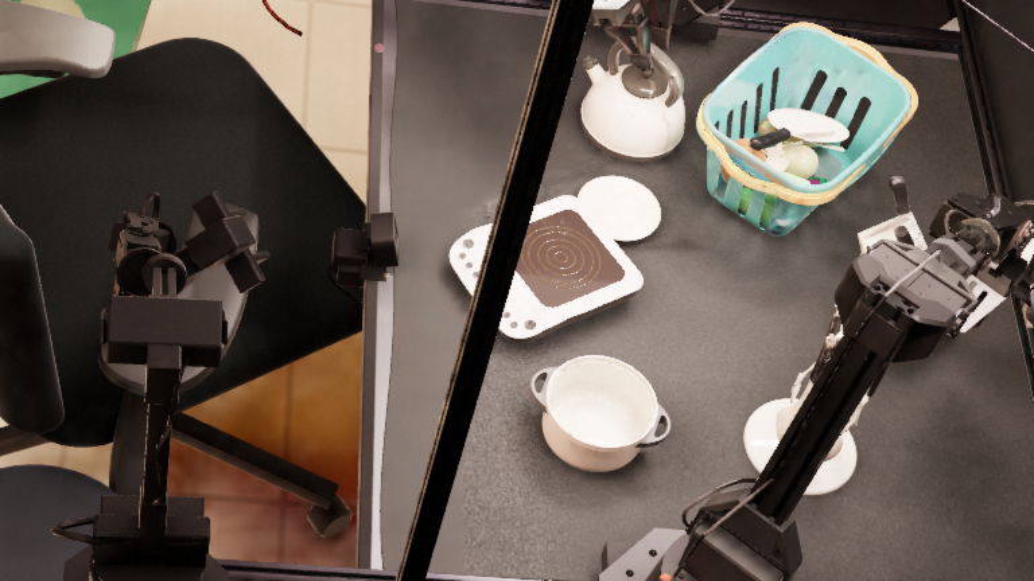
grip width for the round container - 0.12 meters.
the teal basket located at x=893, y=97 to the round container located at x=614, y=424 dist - 0.55 meters.
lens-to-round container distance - 2.24 meters.
